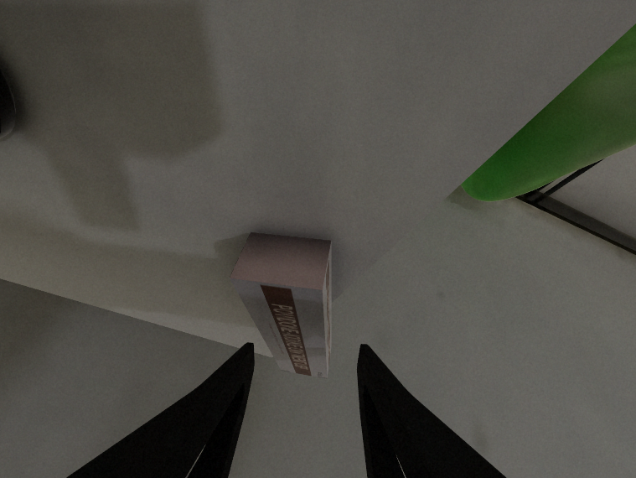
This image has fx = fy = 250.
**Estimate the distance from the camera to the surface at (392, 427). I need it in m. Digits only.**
0.065

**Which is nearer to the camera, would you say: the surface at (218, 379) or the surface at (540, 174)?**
surface at (218, 379)

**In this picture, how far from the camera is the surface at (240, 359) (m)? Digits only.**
0.090

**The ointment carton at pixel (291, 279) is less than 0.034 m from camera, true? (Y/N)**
N

